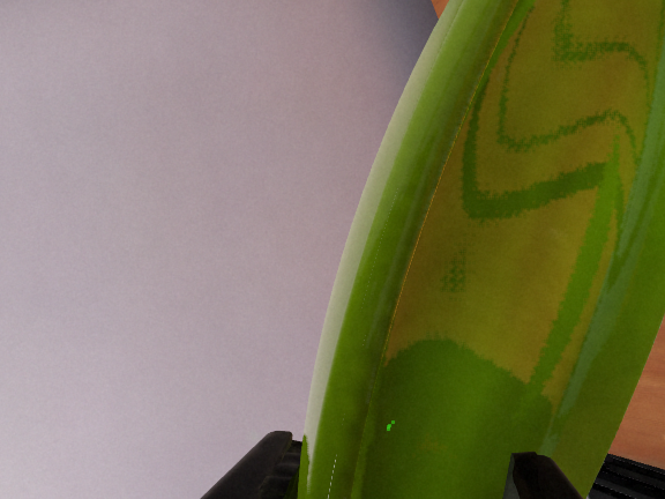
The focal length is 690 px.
* **distance camera to the surface at x=282, y=131:** 28 inches.
* **more distant of the surface at x=416, y=375 / the surface at x=211, y=119:** The surface at x=211, y=119.
* **the surface at x=97, y=462 z-depth:** 25 inches.
* **farther item, the surface at x=645, y=239 vs the surface at x=82, y=191:** The surface at x=82, y=191.
* **the surface at x=342, y=206 range from camera:** 29 inches.
